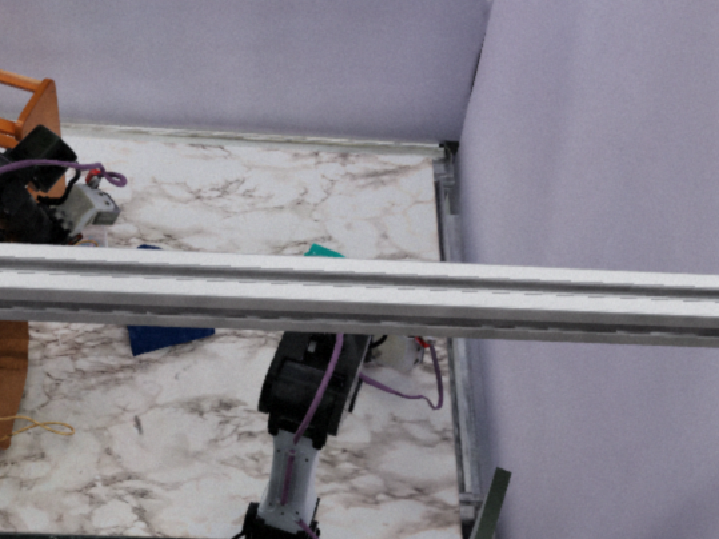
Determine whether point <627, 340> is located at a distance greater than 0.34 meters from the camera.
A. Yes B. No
A. Yes
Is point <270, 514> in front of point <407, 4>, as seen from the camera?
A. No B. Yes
B. Yes
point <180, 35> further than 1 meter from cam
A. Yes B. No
A. Yes
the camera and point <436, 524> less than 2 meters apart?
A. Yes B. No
A. Yes
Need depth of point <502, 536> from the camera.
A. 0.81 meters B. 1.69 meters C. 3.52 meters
B. 1.69 meters
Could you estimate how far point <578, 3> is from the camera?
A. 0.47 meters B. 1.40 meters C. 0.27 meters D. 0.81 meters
B. 1.40 meters
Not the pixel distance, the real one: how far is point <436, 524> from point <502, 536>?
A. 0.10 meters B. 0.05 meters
A. 0.10 meters
